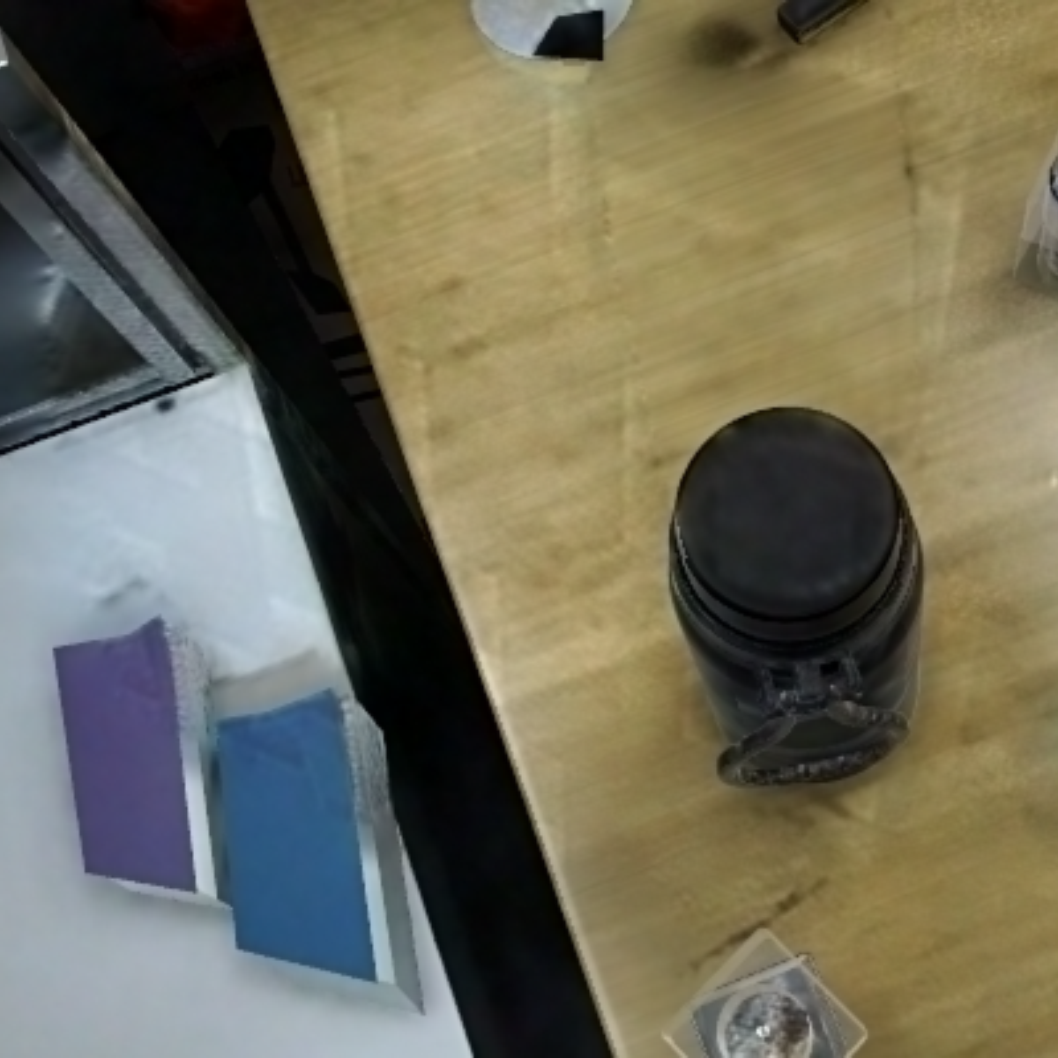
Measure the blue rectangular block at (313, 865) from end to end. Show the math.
Actual size ≈ 11.7 cm
Opposite edges: (289, 703), (332, 991)
Size in pixels = √((332 - 289)² + (991 - 703)²) = 291 px
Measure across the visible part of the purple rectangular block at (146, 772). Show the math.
Actual size ≈ 10.9 cm
Opposite edges: (127, 635), (164, 896)
Size in pixels = √((164 - 127)² + (896 - 635)²) = 264 px
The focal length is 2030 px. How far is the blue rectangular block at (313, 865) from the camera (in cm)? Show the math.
Distance from the camera = focal length · actual size / size in pixels = 2030 · 11.7 / 291 = 81.6 cm
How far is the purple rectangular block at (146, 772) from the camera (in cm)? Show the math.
Distance from the camera = focal length · actual size / size in pixels = 2030 · 10.9 / 264 = 83.8 cm
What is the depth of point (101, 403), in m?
0.90
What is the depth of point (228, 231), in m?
1.77
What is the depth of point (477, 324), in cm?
87.1
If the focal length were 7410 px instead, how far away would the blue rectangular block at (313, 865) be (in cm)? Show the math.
Distance from the camera = focal length · actual size / size in pixels = 7410 · 11.7 / 291 = 297.9 cm
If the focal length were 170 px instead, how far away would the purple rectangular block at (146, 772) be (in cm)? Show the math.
Distance from the camera = focal length · actual size / size in pixels = 170 · 10.9 / 264 = 7.0 cm
